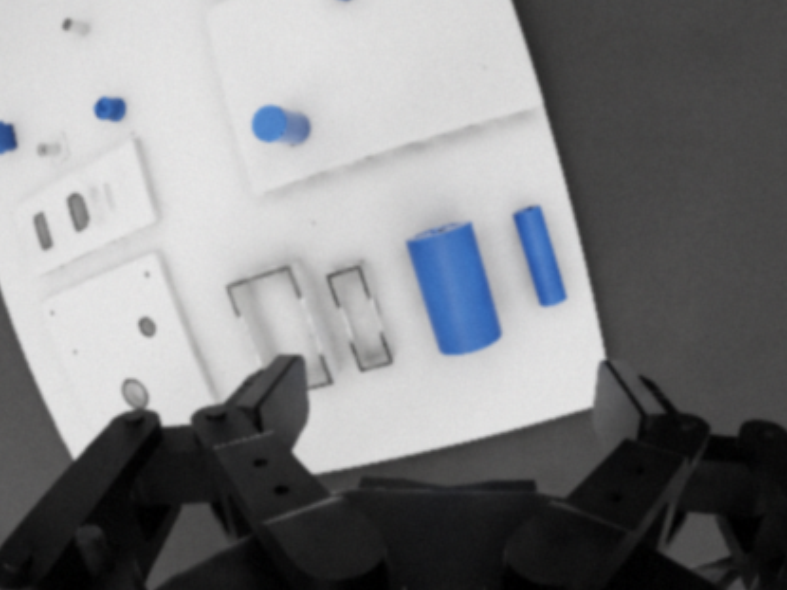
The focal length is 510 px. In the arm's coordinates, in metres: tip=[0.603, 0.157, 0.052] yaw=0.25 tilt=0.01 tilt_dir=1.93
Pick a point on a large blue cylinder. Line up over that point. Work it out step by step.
Large blue cylinder: pixel (444, 247)
Spot straight below the gripper: (453, 305)
Gap right in the picture ≈ -0.004 m
Gap up in the picture ≈ 0.027 m
Picture right, in the arm's axes = (cos(yaw), sin(yaw)) = (cos(0.25), sin(0.25)) = (0.969, 0.247)
Picture up, in the arm's axes = (-sin(yaw), cos(yaw)) = (-0.247, 0.969)
Move = gap right * picture right + gap up * picture up = -0.004 * (0.969, 0.247) + 0.027 * (-0.247, 0.969) = (-0.011, 0.025) m
Target = tip + move = (0.603, 0.157) + (-0.011, 0.025) = (0.592, 0.182) m
Distance to move = sqrt((-0.011)^2 + 0.025^2) = 0.027 m
Lined up before the move (within 0.02 m)? 0.027 >= 0.02, so no
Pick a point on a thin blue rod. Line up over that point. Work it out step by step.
Thin blue rod: pixel (552, 283)
Spot straight below the gripper: (453, 305)
Gap right in the picture ≈ 0.049 m
Gap up in the picture ≈ 0.006 m
Picture right, in the arm's axes = (cos(yaw), sin(yaw)) = (cos(0.25), sin(0.25)) = (0.969, 0.247)
Picture up, in the arm's axes = (-sin(yaw), cos(yaw)) = (-0.247, 0.969)
Move = gap right * picture right + gap up * picture up = 0.049 * (0.969, 0.247) + 0.006 * (-0.247, 0.969) = (0.046, 0.018) m
Target = tip + move = (0.603, 0.157) + (0.046, 0.018) = (0.649, 0.175) m
Distance to move = sqrt(0.046^2 + 0.018^2) = 0.049 m
Lined up before the move (within 0.02 m)? 0.049 >= 0.02, so no
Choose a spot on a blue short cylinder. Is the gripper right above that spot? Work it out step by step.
Blue short cylinder: pixel (287, 122)
Spot straight below the gripper: (453, 305)
Gap right in the picture ≈ -0.071 m
Gap up in the picture ≈ 0.082 m
Picture right, in the arm's axes = (cos(yaw), sin(yaw)) = (cos(0.25), sin(0.25)) = (0.969, 0.247)
Picture up, in the arm's axes = (-sin(yaw), cos(yaw)) = (-0.247, 0.969)
Move = gap right * picture right + gap up * picture up = -0.071 * (0.969, 0.247) + 0.082 * (-0.247, 0.969) = (-0.089, 0.062) m
Target = tip + move = (0.603, 0.157) + (-0.089, 0.062) = (0.514, 0.219) m
Distance to move = sqrt((-0.089)^2 + 0.062^2) = 0.108 m
Lined up (within 0.02 m)? 0.108 >= 0.02, so no
